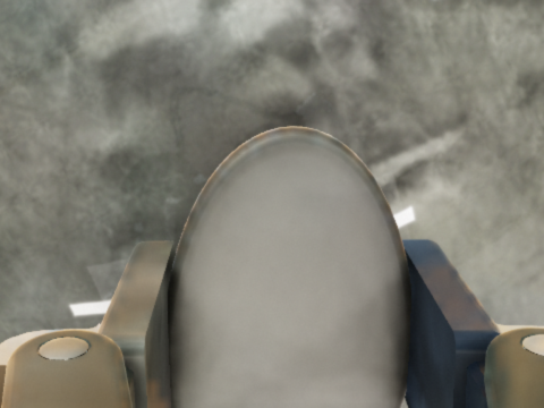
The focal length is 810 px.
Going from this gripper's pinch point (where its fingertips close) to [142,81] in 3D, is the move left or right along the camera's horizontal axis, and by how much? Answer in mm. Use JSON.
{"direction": "left", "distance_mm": 24}

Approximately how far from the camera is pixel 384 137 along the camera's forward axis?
0.459ft

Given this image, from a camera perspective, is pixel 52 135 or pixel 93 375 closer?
pixel 93 375

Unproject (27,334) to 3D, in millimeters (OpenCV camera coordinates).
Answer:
(-30, 16, 98)

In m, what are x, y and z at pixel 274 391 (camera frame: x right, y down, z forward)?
(0.000, 0.027, 0.117)

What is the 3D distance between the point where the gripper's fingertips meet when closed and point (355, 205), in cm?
2.7

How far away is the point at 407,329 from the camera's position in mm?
117

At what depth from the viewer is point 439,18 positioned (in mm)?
140

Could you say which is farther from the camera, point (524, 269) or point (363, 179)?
point (524, 269)

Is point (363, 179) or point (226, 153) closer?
point (363, 179)

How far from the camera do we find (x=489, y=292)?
15.0 centimetres

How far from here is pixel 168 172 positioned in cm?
14.0

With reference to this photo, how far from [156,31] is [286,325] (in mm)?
56

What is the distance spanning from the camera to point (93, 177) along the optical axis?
0.141 metres

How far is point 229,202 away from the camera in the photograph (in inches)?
4.34

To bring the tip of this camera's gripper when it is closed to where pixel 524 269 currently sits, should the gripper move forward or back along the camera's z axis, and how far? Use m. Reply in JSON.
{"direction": "forward", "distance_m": 0.019}

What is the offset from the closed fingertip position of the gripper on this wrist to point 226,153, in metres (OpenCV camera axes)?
(-0.010, -0.024, 0.008)

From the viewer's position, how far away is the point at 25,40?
141mm

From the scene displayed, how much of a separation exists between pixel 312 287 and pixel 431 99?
4.6 cm

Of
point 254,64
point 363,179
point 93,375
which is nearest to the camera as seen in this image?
point 93,375

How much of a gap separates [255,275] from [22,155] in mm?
55

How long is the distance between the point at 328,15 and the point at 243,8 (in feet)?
0.047

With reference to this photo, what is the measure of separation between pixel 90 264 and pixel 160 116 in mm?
30

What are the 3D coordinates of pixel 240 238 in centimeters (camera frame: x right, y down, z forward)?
(-0.4, 0.5, 11.1)

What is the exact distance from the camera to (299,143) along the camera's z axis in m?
0.109

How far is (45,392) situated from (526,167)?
10.0 centimetres

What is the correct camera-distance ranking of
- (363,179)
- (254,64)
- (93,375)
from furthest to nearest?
(254,64) → (363,179) → (93,375)
